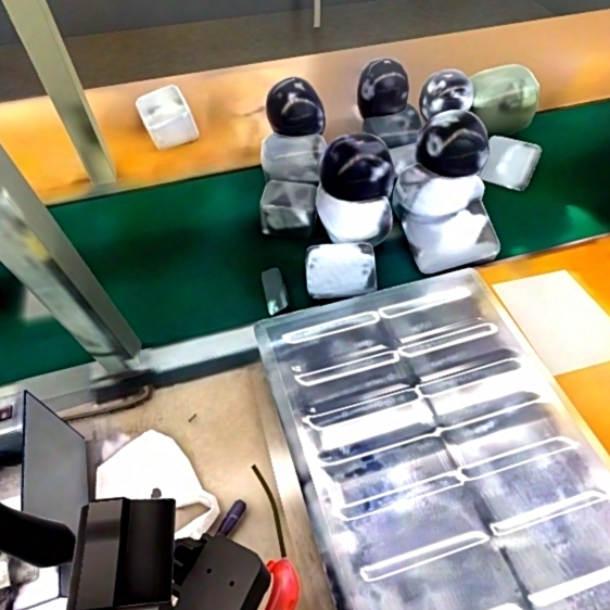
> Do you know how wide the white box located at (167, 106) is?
94 millimetres
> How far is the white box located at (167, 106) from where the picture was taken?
877 millimetres
